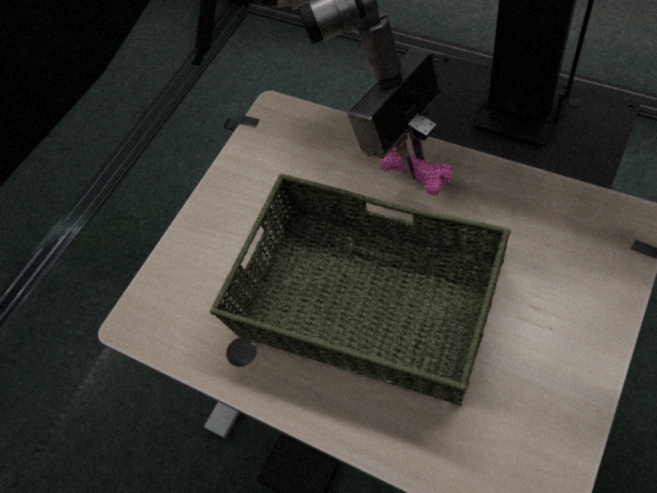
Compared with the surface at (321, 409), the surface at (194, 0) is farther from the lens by 5 feet.
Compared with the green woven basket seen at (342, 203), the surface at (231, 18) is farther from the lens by 4 feet.
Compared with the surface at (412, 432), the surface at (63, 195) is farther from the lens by 4 feet.
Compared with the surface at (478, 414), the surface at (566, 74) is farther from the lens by 3 feet.
